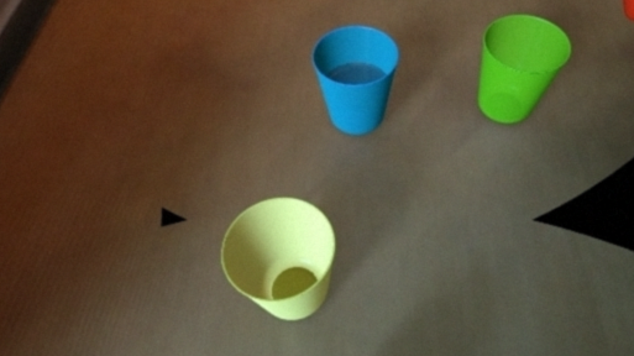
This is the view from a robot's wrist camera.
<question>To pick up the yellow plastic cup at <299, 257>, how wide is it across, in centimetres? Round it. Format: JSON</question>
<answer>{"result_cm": 8}</answer>
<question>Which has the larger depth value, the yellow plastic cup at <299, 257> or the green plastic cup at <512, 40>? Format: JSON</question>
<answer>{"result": "green plastic cup"}</answer>
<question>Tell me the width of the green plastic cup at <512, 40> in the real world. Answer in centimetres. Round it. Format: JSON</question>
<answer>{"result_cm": 7}</answer>
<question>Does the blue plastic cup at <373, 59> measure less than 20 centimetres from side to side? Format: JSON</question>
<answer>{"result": true}</answer>
